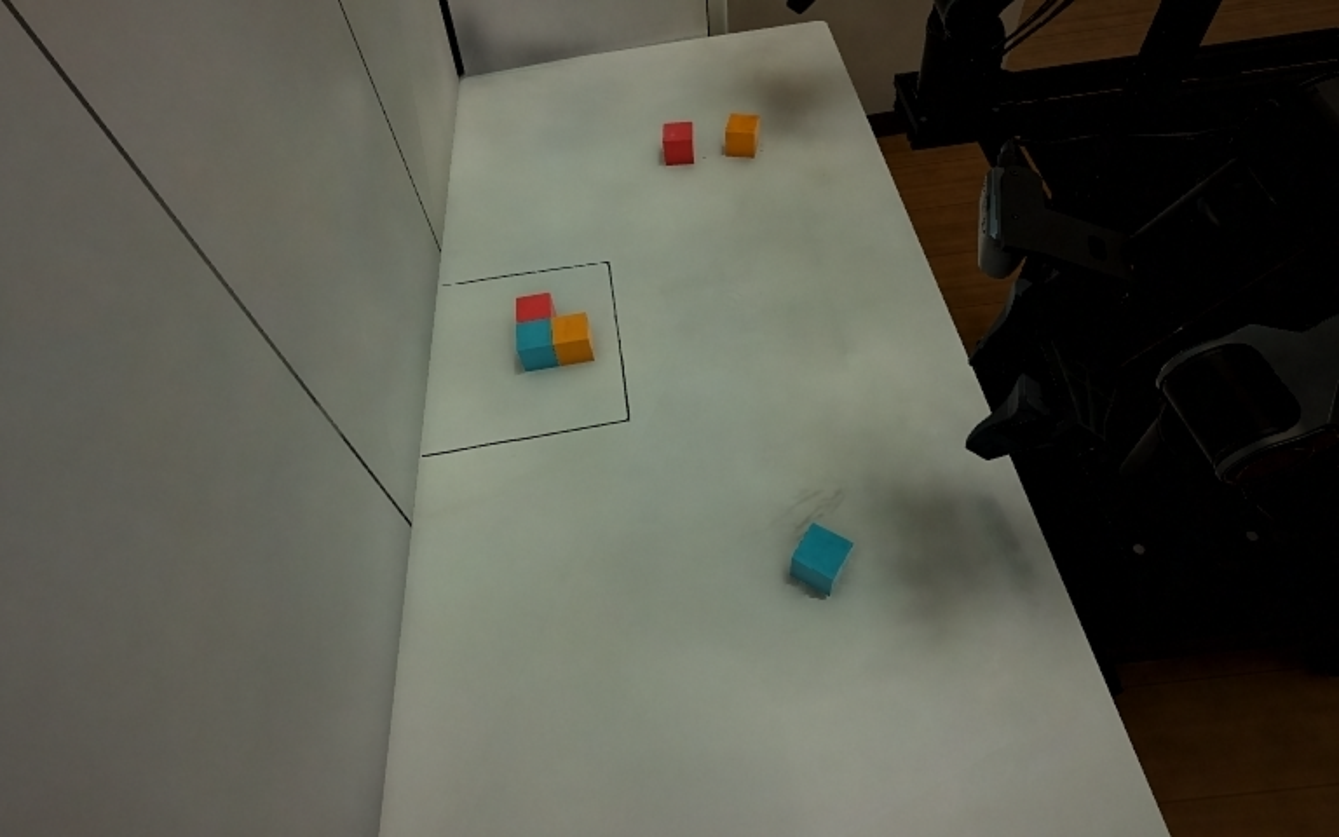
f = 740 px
[INFO] the blue block seen at (822, 555) width: 0.04 m
